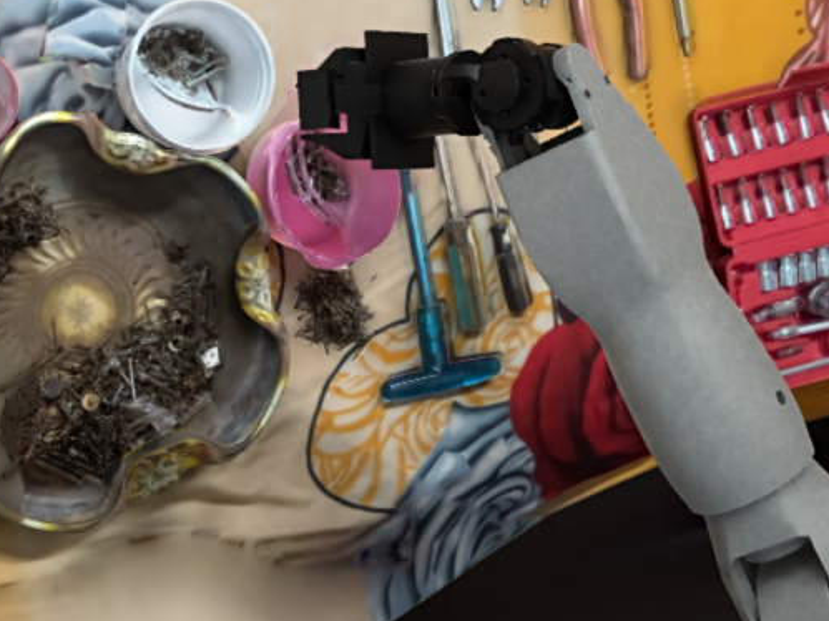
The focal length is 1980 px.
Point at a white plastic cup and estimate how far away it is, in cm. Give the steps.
Pixel: (250, 47)
Edge pixels: (138, 31), (260, 121)
Apparent size = √((260 − 138)² + (121 − 31)²) = 152 px
Real size ≈ 11.7 cm
Distance = focal length × real size / apparent size = 1980 × 11.7 / 152 = 152.4 cm
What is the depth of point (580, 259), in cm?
135.0
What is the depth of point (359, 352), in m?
1.618
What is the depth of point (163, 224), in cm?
155.3
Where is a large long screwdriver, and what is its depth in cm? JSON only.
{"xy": [461, 268], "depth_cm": 162.7}
